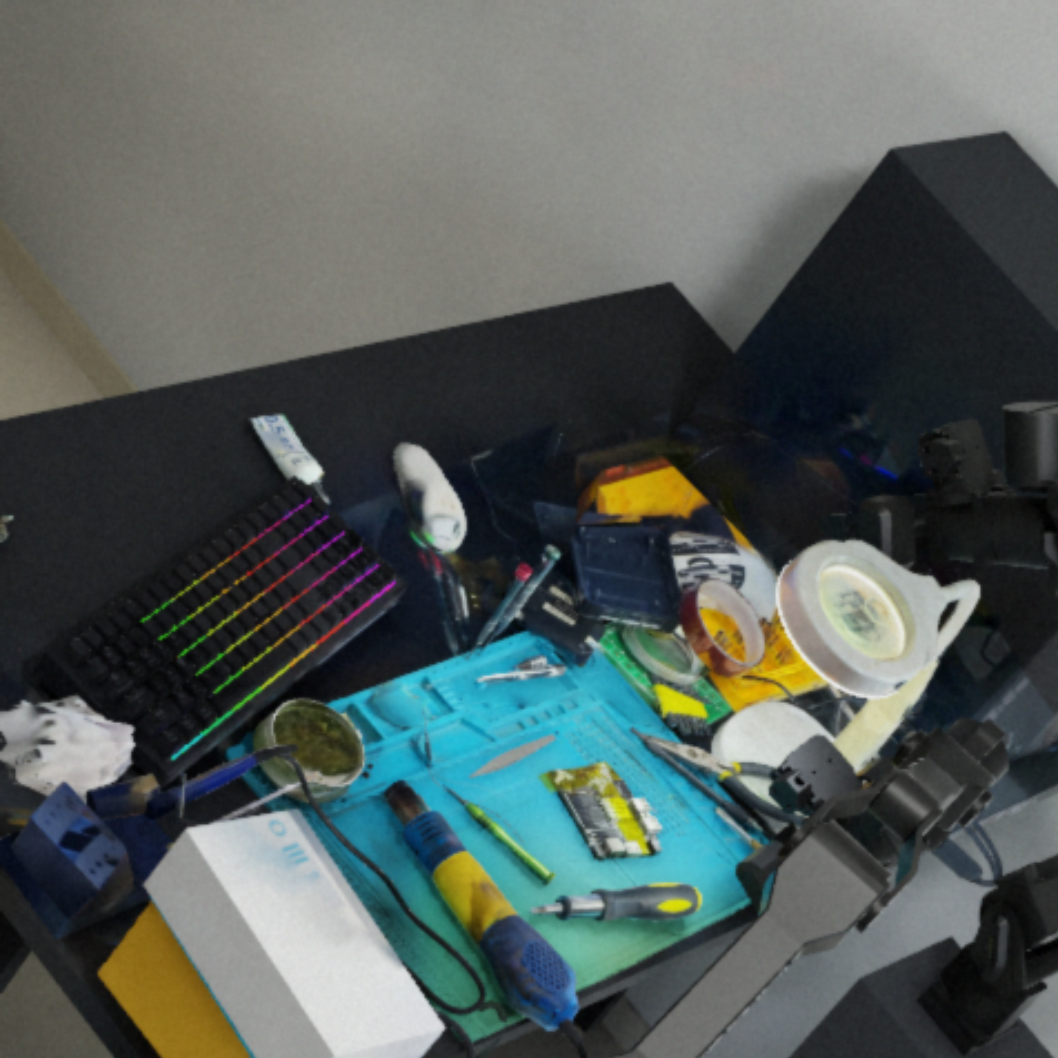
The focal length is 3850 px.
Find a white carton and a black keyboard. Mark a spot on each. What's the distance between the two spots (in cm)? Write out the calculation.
White carton: pixel (294, 945), depth: about 253.9 cm
Black keyboard: pixel (278, 605), depth: about 300.9 cm
Gap across the image: about 22.5 cm
Depth gap = 300.9 - 253.9 = 47.0 cm
Distance = sqrt(gap across the image^2 + depth gap^2) = sqrt(22.5^2 + 47.0^2) = 52.1 cm
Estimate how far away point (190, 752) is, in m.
2.847
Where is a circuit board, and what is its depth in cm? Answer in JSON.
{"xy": [623, 827], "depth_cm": 310.6}
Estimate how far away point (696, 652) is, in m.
3.265
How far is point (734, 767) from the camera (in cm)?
322.3
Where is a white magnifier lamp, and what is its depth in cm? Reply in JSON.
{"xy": [863, 630], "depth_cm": 295.5}
